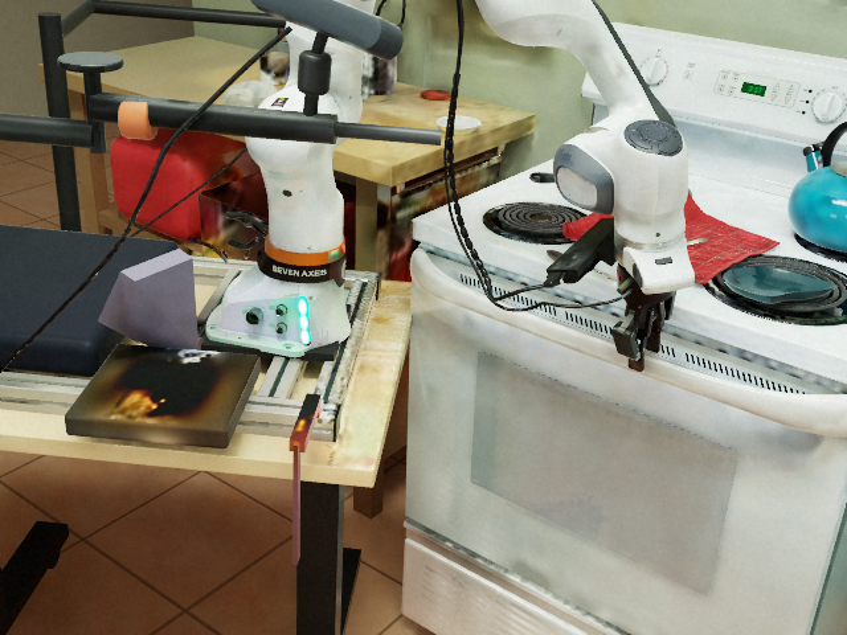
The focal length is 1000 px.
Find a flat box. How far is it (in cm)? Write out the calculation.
Pixel: (204, 398)
Edges: (84, 388), (247, 402)
Size in the image = sqrt((247 - 84)**2 + (402 - 388)**2) = 164 px
Real size ~ 21.4 cm
Depth = focal length * real size / size in the image = 1000 * 21.4 / 164 = 130.5 cm
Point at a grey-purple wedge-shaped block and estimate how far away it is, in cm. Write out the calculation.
Pixel: (148, 306)
Edges: (104, 305), (195, 299)
Size in the image = sqrt((195 - 104)**2 + (305 - 299)**2) = 91 px
Real size ~ 12.7 cm
Depth = focal length * real size / size in the image = 1000 * 12.7 / 91 = 139.6 cm
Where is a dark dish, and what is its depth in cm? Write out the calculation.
Pixel: (762, 277)
Edges: (722, 277), (825, 294)
Size in the image = sqrt((825 - 722)**2 + (294 - 277)**2) = 104 px
Real size ~ 14.1 cm
Depth = focal length * real size / size in the image = 1000 * 14.1 / 104 = 135.6 cm
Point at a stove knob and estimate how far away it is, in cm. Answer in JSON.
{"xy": [827, 101], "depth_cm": 170.3}
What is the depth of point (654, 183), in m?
1.178
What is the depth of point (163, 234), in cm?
257.0
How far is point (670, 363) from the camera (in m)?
1.458
